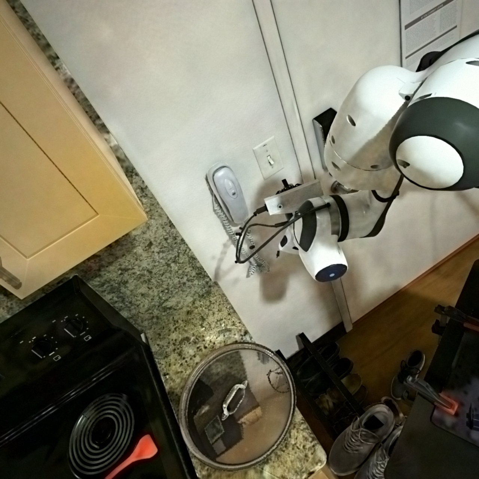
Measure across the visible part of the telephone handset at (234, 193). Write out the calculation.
True size ≈ 5.7 cm
Opposite edges: (222, 199), (242, 190)
Size in pixels = √((242 - 222)² + (199 - 190)²) = 22 px
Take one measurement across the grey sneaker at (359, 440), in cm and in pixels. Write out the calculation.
True size ≈ 30.2 cm
Opposite edges: (333, 472), (392, 402)
Size in pixels = √((392 - 333)² + (472 - 402)²) = 92 px
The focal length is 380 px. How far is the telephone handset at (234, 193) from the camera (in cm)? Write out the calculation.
Distance from the camera = focal length × true size / size in pixels = 380 × 5.7 / 22 = 98.5 cm
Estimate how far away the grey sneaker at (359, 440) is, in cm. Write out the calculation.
Distance from the camera = focal length × true size / size in pixels = 380 × 30.2 / 92 = 124.7 cm
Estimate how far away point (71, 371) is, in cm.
105.4
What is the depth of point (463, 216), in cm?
180.6
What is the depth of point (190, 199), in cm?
103.9
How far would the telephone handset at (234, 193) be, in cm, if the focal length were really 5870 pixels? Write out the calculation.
Distance from the camera = focal length × true size / size in pixels = 5870 × 5.7 / 22 = 1520.9 cm
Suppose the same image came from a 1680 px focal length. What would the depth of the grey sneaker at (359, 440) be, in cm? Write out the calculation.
Distance from the camera = focal length × true size / size in pixels = 1680 × 30.2 / 92 = 551.5 cm
